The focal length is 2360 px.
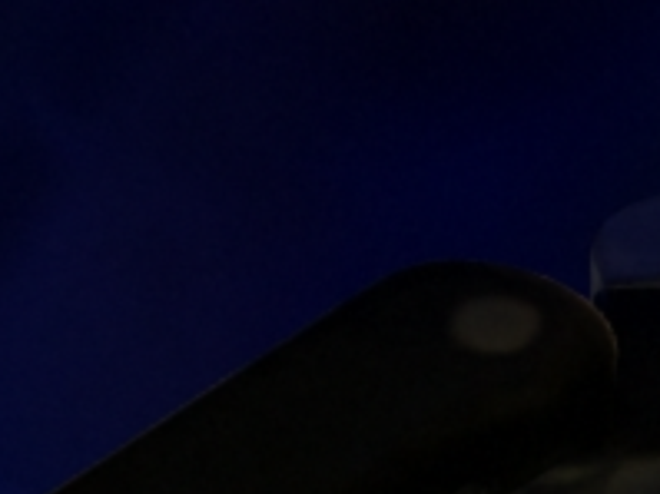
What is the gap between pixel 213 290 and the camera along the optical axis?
221 millimetres

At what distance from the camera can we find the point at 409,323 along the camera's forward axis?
11.8 centimetres

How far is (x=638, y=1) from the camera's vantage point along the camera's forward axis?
24.7cm

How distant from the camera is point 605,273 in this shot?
13.4 centimetres

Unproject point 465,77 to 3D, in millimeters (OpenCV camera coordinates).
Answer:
(15, -18, 256)

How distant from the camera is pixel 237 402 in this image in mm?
112

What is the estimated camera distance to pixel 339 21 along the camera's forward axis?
0.876ft

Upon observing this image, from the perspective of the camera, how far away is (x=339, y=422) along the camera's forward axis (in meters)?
0.110

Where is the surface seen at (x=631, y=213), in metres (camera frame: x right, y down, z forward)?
(0.018, -0.002, 0.140)

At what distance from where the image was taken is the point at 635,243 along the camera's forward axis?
0.448 feet

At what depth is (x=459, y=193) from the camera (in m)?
0.235
